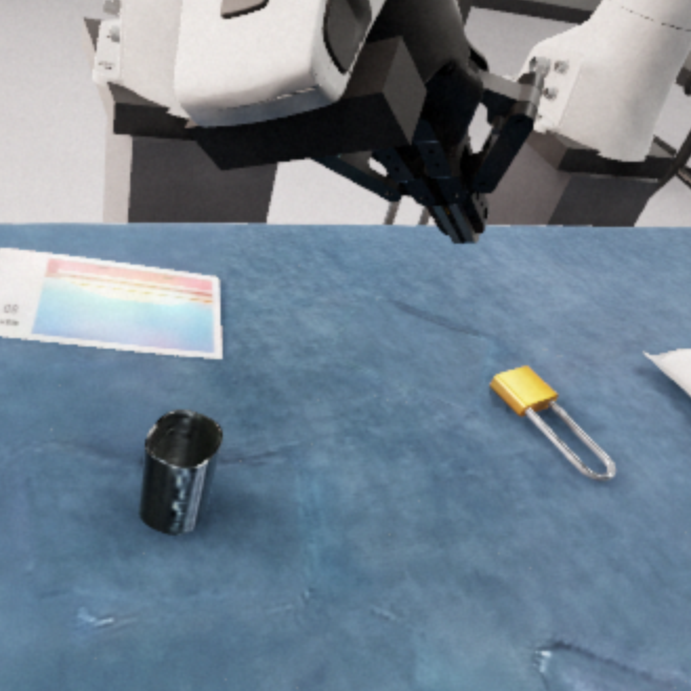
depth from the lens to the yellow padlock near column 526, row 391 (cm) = 50
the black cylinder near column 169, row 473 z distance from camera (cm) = 32
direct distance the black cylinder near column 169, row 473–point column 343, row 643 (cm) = 11
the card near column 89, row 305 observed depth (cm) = 47
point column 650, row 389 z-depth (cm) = 57
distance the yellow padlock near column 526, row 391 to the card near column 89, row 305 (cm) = 29
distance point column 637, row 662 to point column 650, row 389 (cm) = 26
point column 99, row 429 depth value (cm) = 39
